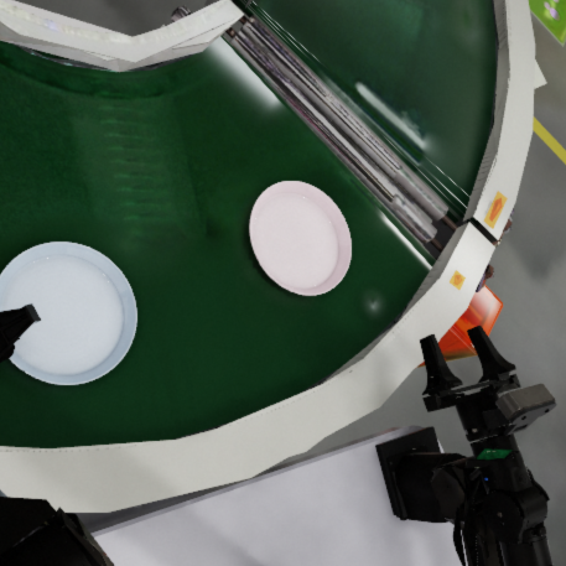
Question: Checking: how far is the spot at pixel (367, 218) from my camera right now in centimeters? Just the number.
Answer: 115.4

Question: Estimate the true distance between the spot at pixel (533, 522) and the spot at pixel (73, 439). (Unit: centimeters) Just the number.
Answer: 57.4

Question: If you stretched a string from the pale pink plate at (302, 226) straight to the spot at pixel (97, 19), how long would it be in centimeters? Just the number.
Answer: 118.9

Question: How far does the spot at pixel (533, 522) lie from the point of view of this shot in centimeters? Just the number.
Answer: 87.9

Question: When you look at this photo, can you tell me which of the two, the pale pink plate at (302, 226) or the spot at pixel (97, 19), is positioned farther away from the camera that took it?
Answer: spot at pixel (97, 19)

